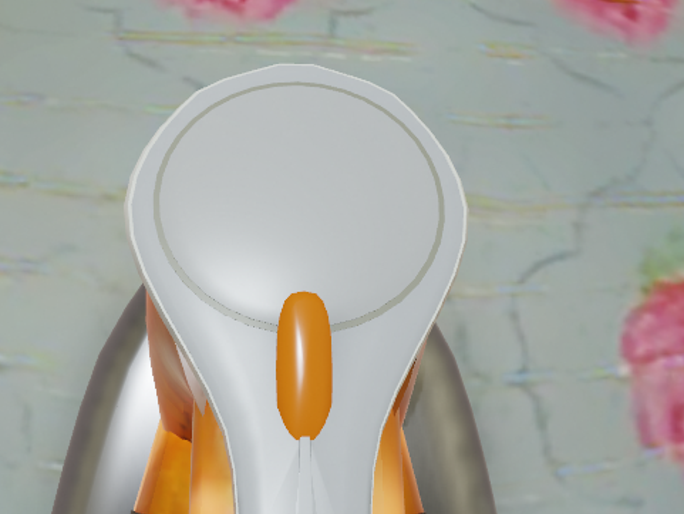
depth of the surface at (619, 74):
247 mm.
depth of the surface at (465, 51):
242 mm.
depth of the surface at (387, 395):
99 mm.
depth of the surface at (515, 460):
202 mm.
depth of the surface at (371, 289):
103 mm.
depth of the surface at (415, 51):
239 mm.
